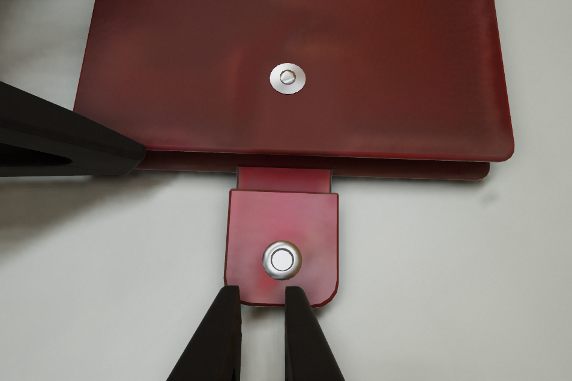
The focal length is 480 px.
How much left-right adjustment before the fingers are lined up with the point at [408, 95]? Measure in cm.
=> That's 3.6 cm to the right.
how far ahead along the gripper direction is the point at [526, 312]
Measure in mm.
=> That'd be 13 mm.
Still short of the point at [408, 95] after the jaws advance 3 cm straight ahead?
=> yes
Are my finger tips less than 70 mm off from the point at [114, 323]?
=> yes
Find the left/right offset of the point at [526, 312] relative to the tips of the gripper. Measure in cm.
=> About 6.5 cm to the right.
